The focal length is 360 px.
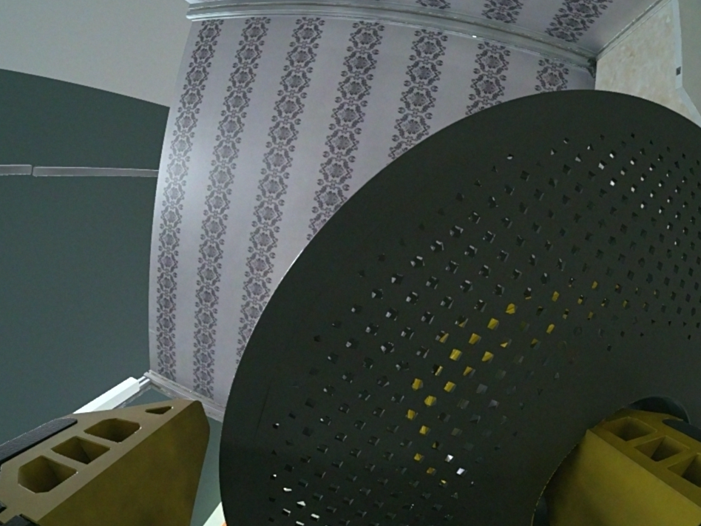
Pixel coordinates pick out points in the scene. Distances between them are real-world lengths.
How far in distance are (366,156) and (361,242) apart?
679mm

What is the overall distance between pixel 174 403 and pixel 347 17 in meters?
0.800

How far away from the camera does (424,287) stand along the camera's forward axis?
0.064 metres

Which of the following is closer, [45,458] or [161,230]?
[45,458]

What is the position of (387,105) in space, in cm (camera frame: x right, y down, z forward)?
(7.5, -31.9, 68.0)

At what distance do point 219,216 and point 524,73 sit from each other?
744mm

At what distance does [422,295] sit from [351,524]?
53 mm

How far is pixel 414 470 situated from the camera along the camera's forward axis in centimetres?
6.4

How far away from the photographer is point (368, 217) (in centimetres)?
6.4

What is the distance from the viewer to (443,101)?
65.4 centimetres

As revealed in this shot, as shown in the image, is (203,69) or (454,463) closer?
(454,463)

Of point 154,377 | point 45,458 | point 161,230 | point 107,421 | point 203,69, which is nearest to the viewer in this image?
point 45,458

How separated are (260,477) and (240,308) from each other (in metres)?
0.811

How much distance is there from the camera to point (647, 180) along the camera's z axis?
2.40 inches

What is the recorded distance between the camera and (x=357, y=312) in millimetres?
129

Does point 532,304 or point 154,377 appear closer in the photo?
point 532,304

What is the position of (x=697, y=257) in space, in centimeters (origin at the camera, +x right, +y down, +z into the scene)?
(8.8, -0.1, 6.1)

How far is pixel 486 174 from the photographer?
2.48 inches

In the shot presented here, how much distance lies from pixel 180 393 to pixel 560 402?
1.047 meters

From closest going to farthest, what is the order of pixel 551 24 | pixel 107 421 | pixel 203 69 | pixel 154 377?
1. pixel 107 421
2. pixel 551 24
3. pixel 203 69
4. pixel 154 377

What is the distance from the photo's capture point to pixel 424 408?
0.210 feet

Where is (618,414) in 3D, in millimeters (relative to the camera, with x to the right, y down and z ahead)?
(65, 37, 65)

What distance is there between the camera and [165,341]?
917mm
